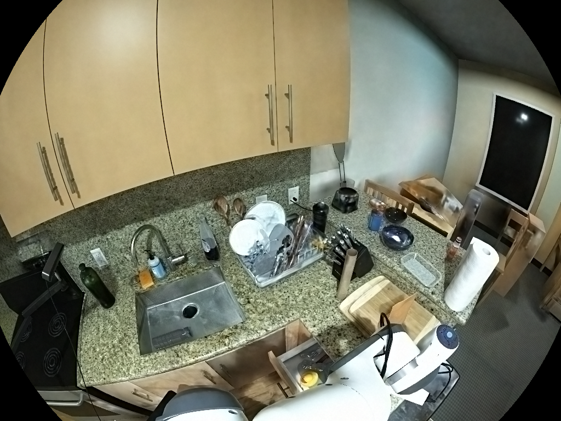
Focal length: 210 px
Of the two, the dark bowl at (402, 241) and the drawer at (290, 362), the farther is the dark bowl.
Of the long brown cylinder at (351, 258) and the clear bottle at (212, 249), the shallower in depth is the long brown cylinder.
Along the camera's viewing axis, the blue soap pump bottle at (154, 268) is 36.6 in out.
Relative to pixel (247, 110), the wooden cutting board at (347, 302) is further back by 7.2 in.
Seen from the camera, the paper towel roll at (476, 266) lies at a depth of 19.5 in.
